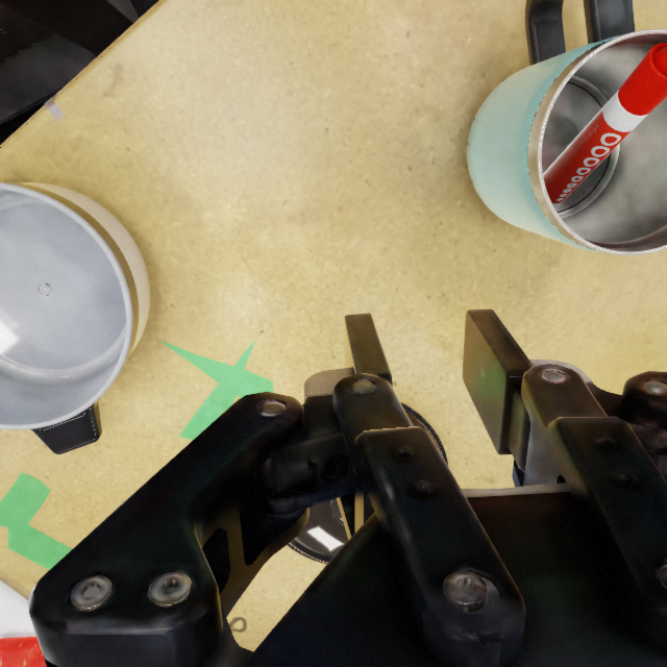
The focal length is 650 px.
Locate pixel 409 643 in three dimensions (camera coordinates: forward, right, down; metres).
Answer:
(0.075, 0.009, 0.036)

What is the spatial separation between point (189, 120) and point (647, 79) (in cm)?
22.7

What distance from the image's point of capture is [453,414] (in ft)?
1.345

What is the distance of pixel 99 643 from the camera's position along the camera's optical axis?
0.255 feet

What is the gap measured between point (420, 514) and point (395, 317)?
30.7cm

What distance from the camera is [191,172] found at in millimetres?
361

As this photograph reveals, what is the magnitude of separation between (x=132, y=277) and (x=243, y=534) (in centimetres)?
23.6

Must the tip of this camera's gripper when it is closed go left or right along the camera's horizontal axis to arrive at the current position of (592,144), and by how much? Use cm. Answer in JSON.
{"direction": "right", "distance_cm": 9.6}

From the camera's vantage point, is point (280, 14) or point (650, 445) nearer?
point (650, 445)

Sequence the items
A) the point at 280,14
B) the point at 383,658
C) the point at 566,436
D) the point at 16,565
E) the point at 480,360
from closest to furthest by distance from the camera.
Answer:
the point at 383,658, the point at 566,436, the point at 480,360, the point at 280,14, the point at 16,565

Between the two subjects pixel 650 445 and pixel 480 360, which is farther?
pixel 480 360

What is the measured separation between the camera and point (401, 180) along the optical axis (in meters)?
0.369

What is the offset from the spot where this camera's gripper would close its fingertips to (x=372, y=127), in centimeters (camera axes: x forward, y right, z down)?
(18.6, -0.1, -11.7)

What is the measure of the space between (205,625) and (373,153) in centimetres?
31.8

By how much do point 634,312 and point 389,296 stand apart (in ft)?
0.500

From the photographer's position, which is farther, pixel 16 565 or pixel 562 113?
pixel 16 565

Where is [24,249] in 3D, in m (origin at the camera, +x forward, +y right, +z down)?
(0.364, -0.174, -0.047)

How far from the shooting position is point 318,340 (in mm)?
392

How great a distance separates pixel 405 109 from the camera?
359 millimetres

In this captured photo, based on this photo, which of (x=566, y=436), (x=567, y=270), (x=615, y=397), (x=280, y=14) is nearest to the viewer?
(x=566, y=436)

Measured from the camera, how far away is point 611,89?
0.336m

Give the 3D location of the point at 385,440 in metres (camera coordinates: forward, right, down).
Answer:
(0.103, 0.008, 0.017)

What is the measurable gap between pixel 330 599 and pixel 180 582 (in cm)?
1.9

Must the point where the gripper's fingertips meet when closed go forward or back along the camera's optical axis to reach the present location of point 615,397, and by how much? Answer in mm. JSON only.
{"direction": "back", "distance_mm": 43}

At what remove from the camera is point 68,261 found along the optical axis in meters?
0.367

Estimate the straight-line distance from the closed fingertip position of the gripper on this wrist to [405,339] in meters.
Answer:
0.221

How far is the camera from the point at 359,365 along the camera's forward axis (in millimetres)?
142
